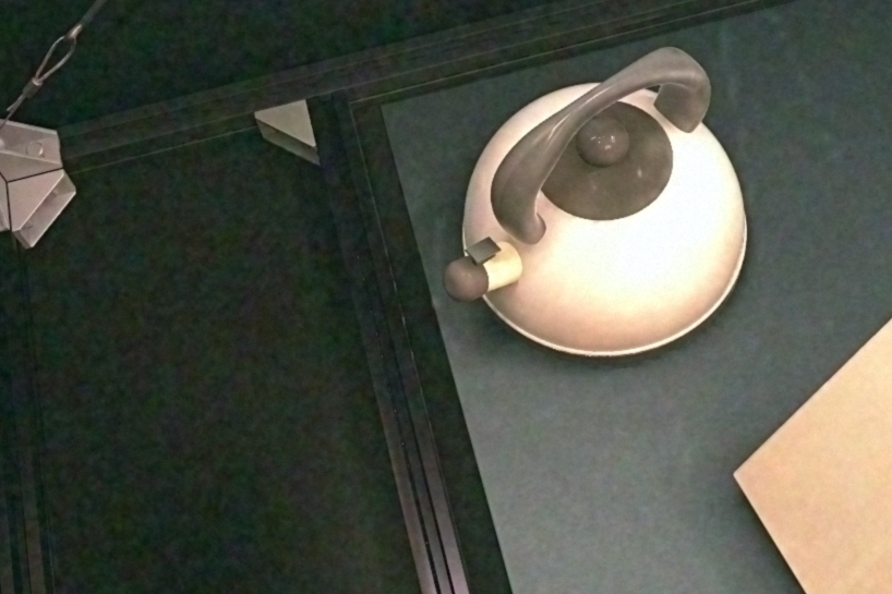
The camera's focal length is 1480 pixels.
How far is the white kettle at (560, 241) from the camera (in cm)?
64.0
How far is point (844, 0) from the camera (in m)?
0.725
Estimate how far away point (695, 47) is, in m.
0.721
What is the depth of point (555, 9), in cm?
71.8
